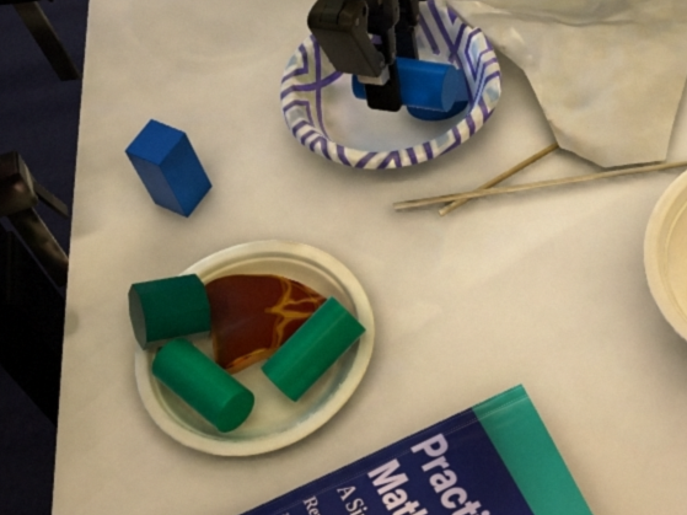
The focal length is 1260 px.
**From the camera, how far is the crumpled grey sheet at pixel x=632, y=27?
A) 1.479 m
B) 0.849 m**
B

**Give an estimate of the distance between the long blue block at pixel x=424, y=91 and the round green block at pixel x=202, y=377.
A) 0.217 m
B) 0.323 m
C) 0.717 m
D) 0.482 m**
A

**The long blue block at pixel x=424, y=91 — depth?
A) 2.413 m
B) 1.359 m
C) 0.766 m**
C

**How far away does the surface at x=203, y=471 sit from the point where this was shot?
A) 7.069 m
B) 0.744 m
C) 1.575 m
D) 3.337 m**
B

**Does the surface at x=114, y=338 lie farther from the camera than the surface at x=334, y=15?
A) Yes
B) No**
A

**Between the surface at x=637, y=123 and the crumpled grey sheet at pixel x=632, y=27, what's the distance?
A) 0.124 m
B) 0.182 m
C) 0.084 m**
C

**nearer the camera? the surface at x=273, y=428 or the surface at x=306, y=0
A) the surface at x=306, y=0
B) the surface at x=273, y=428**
B

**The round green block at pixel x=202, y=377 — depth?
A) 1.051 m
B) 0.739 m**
B

